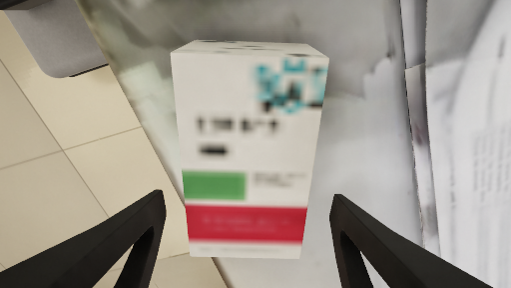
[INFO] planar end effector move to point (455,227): 11 cm right, 3 cm down
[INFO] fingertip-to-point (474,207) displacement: 12 cm right, 2 cm down, 2 cm forward
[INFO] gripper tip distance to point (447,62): 10 cm
